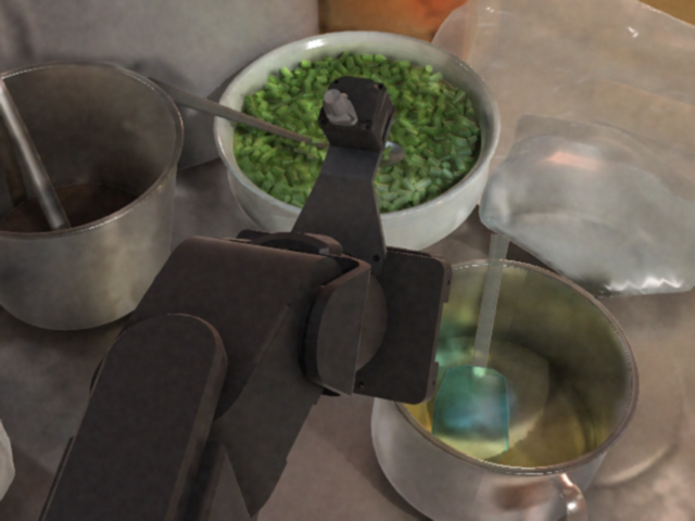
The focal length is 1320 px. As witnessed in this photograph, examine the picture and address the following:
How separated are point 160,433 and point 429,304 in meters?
0.180

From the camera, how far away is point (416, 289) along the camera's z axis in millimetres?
577

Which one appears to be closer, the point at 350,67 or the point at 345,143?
the point at 345,143

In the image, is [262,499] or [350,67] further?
[350,67]

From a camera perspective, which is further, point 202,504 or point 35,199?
point 35,199

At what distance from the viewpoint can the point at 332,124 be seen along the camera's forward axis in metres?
0.576

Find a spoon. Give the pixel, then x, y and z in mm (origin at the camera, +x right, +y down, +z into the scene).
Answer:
(198, 104), at (-91, -95, 805)

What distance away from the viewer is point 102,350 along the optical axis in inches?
30.70

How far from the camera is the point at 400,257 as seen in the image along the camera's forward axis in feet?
1.904

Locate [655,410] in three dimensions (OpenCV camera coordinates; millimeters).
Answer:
(173, 85, 740)

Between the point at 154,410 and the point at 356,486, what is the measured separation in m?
0.292

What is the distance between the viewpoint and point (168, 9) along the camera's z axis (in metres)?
0.786

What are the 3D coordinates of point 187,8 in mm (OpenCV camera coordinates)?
(-96, -152, 791)

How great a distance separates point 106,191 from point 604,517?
371mm

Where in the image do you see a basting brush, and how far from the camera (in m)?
(462, 416), 0.701 m

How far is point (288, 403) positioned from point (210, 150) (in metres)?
0.415

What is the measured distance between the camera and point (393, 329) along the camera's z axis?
581 mm

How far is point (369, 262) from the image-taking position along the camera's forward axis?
0.582 meters

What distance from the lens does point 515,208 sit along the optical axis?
0.786 meters
